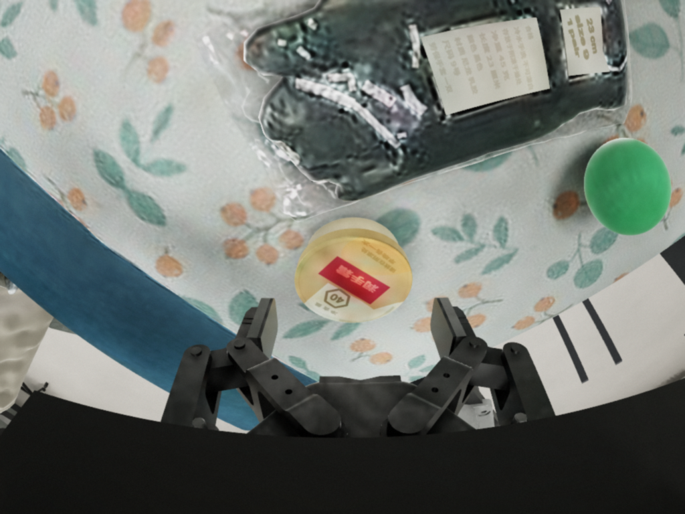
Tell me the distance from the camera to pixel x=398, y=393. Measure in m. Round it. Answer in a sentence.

I'd say 0.12 metres.

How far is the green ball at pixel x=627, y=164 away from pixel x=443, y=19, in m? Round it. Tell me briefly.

Approximately 0.13 metres.

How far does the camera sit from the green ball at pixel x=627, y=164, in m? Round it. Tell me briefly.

Maybe 0.14 metres.

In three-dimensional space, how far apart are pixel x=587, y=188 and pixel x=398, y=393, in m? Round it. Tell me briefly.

About 0.17 metres apart.

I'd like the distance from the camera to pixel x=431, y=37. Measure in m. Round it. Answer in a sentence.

The camera is 0.13 metres from pixel x=431, y=37.

